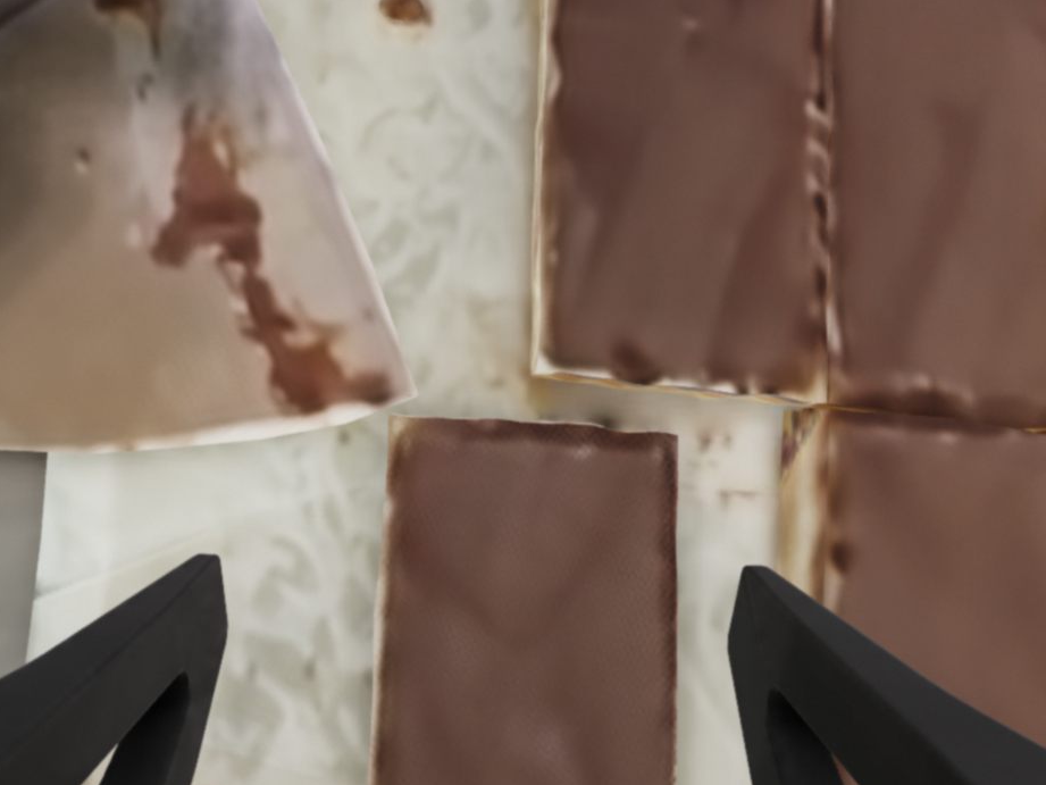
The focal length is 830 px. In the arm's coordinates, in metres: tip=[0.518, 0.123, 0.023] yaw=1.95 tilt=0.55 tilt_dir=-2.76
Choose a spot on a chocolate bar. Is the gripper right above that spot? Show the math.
Chocolate bar: at (686, 158)
Where the gripper would land: (475, 549)
Error right in the image ≈ 0.038 m
Error up in the image ≈ 0.076 m
Image right, in the arm's axes = (cos(yaw), sin(yaw)) = (cos(1.95), sin(1.95)) = (-0.370, 0.929)
Image up, in the arm's axes = (-sin(yaw), cos(yaw)) = (-0.929, -0.370)
Move = error right * image right + error up * image up = 0.038 * (-0.370, 0.929) + 0.076 * (-0.929, -0.370) = (-0.085, 0.007) m
Target = tip + move = (0.518, 0.123) + (-0.085, 0.007) = (0.433, 0.130) m
Distance to move = sqrt((-0.085)^2 + 0.007^2) = 0.085 m
Lined up (within 0.02 m)? 0.085 >= 0.02, so no
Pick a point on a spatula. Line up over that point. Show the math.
Spatula: at (98, 91)
Where the gripper would land: (475, 549)
Error right in the image ≈ -0.088 m
Error up in the image ≈ 0.093 m
Image right, in the arm's axes = (cos(yaw), sin(yaw)) = (cos(1.95), sin(1.95)) = (-0.370, 0.929)
Image up, in the arm's axes = (-sin(yaw), cos(yaw)) = (-0.929, -0.370)
Move = error right * image right + error up * image up = -0.088 * (-0.370, 0.929) + 0.093 * (-0.929, -0.370) = (-0.054, -0.116) m
Target = tip + move = (0.518, 0.123) + (-0.054, -0.116) = (0.464, 0.007) m
Distance to move = sqrt((-0.054)^2 + (-0.116)^2) = 0.128 m
Already lined up (within 0.02 m)? 0.128 >= 0.02, so no
